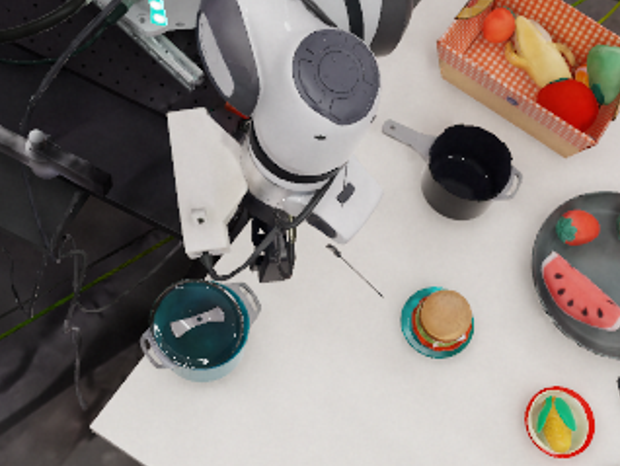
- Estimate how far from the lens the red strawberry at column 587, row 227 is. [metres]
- Close to 1.24 metres.
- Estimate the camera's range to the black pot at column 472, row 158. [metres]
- Roughly 1.32 metres.
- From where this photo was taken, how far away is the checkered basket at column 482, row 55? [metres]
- 1.39 metres from the camera.
